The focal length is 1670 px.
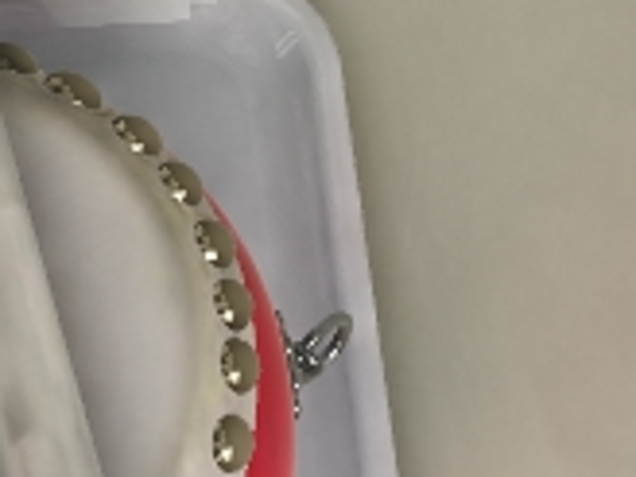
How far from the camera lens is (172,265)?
10.81 inches

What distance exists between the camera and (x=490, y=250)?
0.398 meters

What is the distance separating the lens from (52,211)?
0.277 m

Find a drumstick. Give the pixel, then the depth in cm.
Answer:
[32,451], 24.5 cm

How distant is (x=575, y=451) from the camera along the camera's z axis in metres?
0.380

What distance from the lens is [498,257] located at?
0.397 m

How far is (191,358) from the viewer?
268mm

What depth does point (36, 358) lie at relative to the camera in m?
0.251
